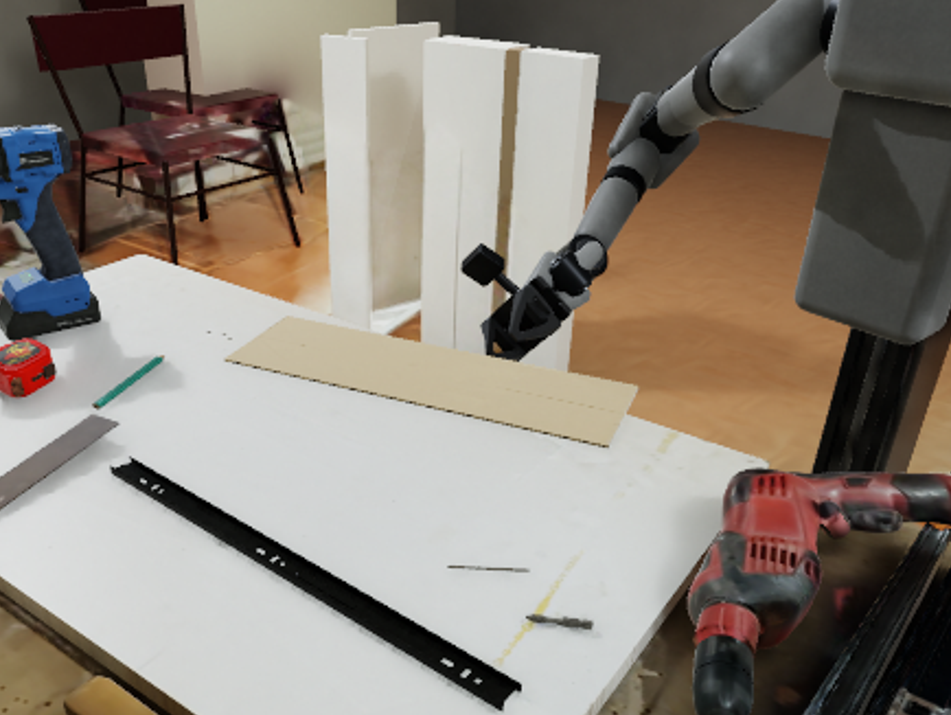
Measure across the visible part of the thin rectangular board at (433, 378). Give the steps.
Physical size ≈ 45.0 cm
Opposite edges: (249, 342), (624, 417)
Size in the image = √((624 − 249)² + (417 − 342)²) = 382 px
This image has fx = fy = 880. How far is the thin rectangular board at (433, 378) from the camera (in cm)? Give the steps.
Depth = focal length × physical size ÷ size in the image = 880 × 45.0 ÷ 382 = 103.7 cm
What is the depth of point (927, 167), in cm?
98.2
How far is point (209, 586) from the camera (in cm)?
69.1
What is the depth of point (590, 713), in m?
0.60
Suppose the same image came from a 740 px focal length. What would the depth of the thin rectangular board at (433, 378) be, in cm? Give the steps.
Depth = focal length × physical size ÷ size in the image = 740 × 45.0 ÷ 382 = 87.2 cm
